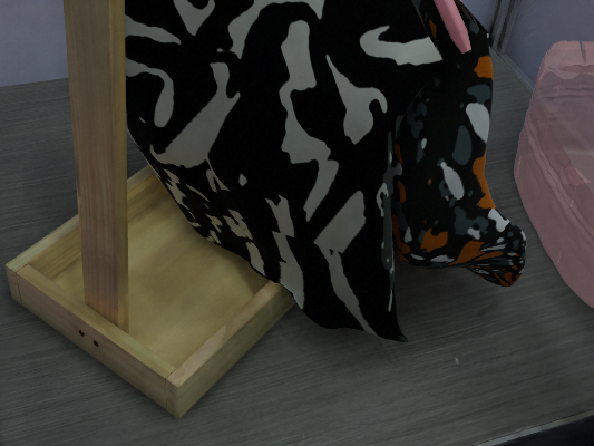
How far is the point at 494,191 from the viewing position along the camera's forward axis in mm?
1135

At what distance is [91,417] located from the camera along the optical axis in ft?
2.734

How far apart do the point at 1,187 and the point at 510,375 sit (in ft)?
2.080

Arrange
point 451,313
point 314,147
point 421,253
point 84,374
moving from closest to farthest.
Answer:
point 314,147, point 421,253, point 84,374, point 451,313

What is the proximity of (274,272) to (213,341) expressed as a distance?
10.4cm

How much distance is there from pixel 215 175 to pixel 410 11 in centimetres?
30.2

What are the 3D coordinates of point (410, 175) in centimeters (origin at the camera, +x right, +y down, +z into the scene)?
(9.3, -3.9, 71.3)

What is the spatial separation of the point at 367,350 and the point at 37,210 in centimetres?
42.6

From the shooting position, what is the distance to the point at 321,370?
90.0 cm

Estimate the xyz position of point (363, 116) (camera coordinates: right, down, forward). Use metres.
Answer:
(0.051, -0.081, 0.663)

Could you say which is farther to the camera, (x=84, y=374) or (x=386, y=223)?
(x=84, y=374)

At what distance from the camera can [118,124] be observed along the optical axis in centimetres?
67.4

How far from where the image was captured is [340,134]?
692 mm

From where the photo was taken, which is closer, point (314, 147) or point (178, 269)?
point (314, 147)

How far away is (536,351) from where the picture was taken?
0.947 meters

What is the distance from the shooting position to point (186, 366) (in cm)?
82.2

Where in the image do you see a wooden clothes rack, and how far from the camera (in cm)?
(140,278), 96.0 cm

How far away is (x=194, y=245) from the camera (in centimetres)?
100.3
